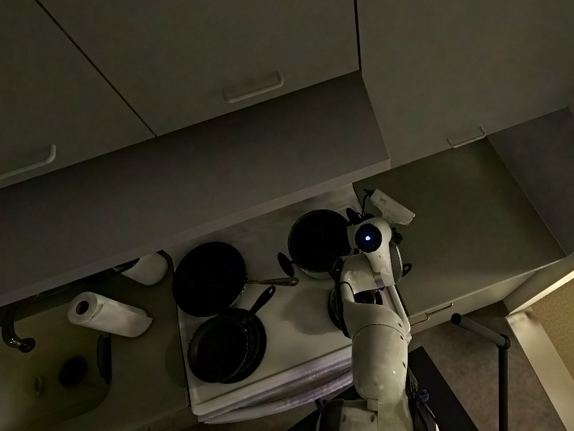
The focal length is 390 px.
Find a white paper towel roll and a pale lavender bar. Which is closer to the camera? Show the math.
White paper towel roll: pixel (92, 316), depth ~ 113.2 cm
Pale lavender bar: pixel (337, 386), depth ~ 127.9 cm
Compare the depths: 113.2 < 127.9
Closer to the camera: white paper towel roll
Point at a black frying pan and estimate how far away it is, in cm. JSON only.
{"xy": [198, 280], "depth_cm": 143.7}
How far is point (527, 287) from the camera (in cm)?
173.4
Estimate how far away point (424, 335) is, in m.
2.115
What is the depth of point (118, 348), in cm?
136.0
